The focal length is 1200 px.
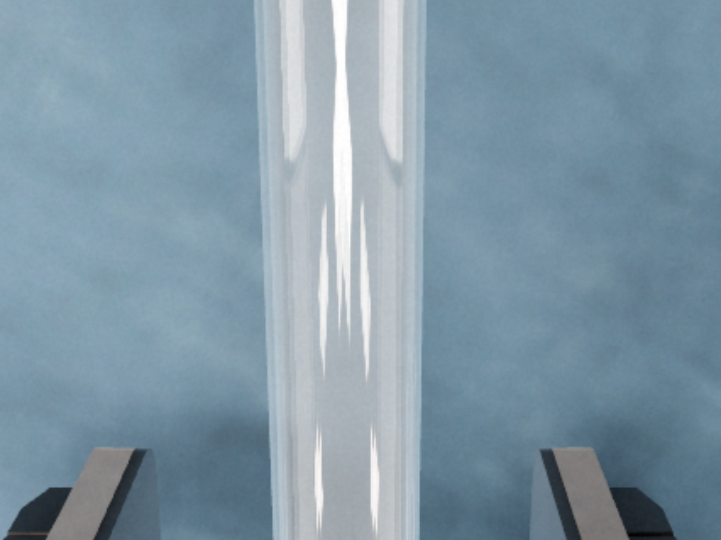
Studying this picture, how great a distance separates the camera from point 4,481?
17.1cm

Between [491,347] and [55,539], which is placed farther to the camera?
[491,347]

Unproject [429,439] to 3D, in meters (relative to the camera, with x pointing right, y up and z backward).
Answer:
(0.010, -0.024, -0.168)

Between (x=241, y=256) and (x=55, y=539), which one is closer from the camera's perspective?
(x=55, y=539)

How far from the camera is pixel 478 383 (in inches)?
6.52

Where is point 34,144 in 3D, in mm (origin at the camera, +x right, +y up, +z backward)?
(-42, 16, -155)

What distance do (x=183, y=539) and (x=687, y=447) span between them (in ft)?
0.241

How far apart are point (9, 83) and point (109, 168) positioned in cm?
1.6

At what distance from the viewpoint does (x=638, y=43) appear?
5.91 inches

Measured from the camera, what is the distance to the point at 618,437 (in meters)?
0.168

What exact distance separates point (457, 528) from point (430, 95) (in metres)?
0.063

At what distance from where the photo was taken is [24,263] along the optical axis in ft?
0.526

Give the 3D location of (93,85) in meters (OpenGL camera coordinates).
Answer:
(-0.033, 0.023, -0.153)

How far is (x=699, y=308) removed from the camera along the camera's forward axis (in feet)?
0.530

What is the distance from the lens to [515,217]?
0.517 feet

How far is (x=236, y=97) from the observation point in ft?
0.501

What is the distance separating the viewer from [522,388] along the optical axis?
0.544 feet

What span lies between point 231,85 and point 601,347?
6.1 centimetres

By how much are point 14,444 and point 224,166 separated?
5.1 centimetres

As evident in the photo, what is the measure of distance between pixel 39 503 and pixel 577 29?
0.087 m
